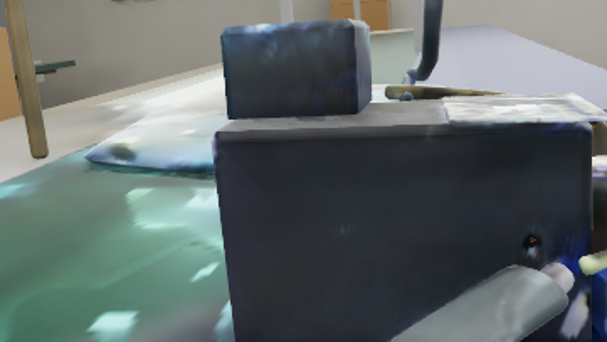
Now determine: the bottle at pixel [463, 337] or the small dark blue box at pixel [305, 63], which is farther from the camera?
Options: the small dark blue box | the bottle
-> the small dark blue box
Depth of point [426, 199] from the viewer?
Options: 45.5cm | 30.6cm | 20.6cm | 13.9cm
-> 30.6cm
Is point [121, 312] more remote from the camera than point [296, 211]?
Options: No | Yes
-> Yes
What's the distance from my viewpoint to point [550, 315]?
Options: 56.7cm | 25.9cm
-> 25.9cm
